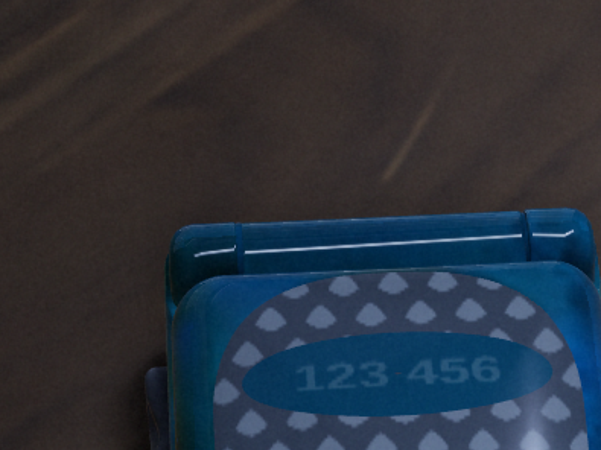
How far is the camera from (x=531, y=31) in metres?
0.412

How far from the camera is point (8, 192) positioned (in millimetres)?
399

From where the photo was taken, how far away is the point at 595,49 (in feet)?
1.348

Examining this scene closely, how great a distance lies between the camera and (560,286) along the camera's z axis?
1.170 ft

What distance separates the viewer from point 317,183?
400 mm

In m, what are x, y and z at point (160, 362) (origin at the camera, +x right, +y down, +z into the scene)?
(-0.017, 0.017, 0.386)

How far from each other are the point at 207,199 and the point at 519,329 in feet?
0.200

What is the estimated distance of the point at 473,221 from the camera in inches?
14.42

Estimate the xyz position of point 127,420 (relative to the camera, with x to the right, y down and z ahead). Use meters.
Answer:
(-0.021, 0.024, 0.382)

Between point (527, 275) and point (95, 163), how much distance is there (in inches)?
2.77

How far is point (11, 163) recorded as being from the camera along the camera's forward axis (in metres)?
0.401

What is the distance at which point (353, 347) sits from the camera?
351mm

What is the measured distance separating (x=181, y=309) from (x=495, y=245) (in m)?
0.038

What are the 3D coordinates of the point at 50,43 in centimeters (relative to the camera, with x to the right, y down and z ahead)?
(-3.3, -2.4, 41.1)

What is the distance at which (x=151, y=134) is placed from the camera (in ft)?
1.325
